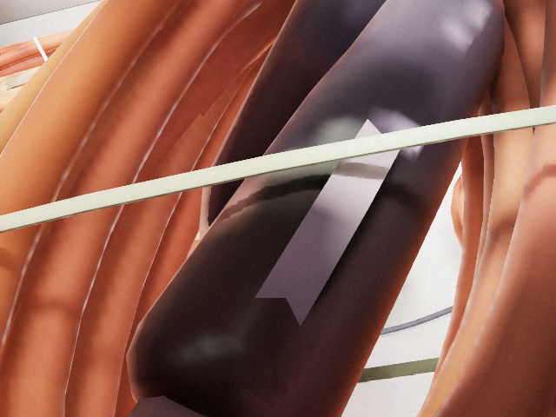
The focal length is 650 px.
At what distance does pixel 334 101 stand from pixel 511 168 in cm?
2.3

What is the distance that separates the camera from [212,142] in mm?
110

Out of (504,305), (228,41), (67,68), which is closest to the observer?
(504,305)

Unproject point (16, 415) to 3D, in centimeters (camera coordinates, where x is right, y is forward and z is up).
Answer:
(-2.5, 6.2, -2.0)

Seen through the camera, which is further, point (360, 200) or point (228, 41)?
point (228, 41)

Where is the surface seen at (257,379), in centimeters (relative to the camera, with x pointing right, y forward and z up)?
(-0.2, 5.0, -1.3)

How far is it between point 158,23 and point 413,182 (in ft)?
0.151

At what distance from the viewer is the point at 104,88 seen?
81mm

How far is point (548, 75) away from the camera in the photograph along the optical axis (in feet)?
0.255

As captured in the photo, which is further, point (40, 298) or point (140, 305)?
point (140, 305)

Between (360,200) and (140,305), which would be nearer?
(360,200)

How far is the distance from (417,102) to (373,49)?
0.010 meters

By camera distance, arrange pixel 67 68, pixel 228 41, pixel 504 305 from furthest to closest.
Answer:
1. pixel 228 41
2. pixel 67 68
3. pixel 504 305

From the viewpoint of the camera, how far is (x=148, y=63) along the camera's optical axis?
0.092m

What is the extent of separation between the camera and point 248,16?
0.377 ft

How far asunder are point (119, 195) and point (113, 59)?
0.099ft

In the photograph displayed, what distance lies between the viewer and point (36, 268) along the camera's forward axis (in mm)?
73

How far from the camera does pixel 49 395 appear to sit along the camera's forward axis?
0.213ft

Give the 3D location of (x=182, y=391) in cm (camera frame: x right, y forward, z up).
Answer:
(-0.7, 5.1, -1.4)

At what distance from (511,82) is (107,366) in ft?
0.206

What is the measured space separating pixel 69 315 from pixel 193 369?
2.7 cm

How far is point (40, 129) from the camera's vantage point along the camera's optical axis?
73 mm

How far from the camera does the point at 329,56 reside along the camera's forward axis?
3.52 inches
